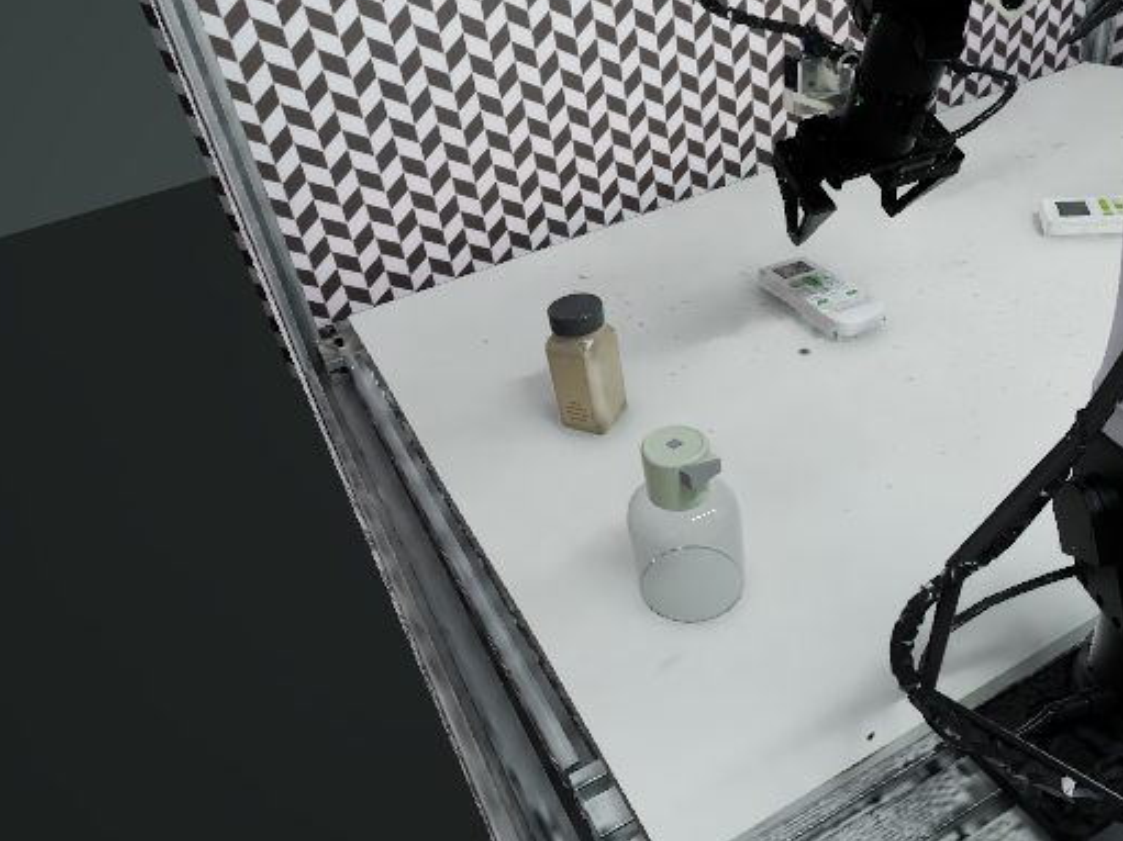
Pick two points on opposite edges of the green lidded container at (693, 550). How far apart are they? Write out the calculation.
Real size ≈ 6.3 cm
Opposite edges: (633, 556), (742, 546)
Size in pixels = sqrt((742 - 633)^2 + (556 - 546)^2) = 109 px
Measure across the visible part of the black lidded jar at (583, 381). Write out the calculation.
Real size ≈ 5.7 cm
Opposite edges: (554, 387), (624, 375)
Size in pixels = sqrt((624 - 554)^2 + (387 - 375)^2) = 71 px
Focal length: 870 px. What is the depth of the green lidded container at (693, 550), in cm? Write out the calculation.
Distance = focal length * real size / size in pixels = 870 * 6.3 / 109 = 50.3 cm
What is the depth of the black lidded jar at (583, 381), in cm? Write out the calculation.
Distance = focal length * real size / size in pixels = 870 * 5.7 / 71 = 69.8 cm
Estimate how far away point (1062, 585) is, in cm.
50.2
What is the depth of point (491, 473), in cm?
67.7
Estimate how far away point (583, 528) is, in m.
0.608
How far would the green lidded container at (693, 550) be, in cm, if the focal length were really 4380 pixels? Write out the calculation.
Distance = focal length * real size / size in pixels = 4380 * 6.3 / 109 = 253.2 cm
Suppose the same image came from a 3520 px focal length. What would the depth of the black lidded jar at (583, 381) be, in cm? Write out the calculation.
Distance = focal length * real size / size in pixels = 3520 * 5.7 / 71 = 282.6 cm
